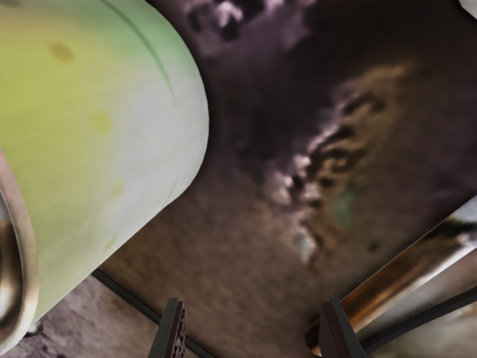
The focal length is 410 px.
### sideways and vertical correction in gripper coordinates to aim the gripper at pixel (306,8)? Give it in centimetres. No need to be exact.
Right by 3 centimetres / up by 12 centimetres.

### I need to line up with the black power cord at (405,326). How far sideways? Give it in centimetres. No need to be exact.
Right by 10 centimetres.

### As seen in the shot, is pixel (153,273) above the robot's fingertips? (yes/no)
Yes.

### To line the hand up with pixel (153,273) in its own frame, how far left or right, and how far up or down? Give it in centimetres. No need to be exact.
Left by 7 centimetres / down by 7 centimetres.

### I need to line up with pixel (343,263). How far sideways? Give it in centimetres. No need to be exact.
Right by 6 centimetres.

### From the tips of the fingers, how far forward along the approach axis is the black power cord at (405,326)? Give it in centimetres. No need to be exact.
Approximately 9 centimetres.

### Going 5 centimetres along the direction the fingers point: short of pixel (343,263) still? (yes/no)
Yes.

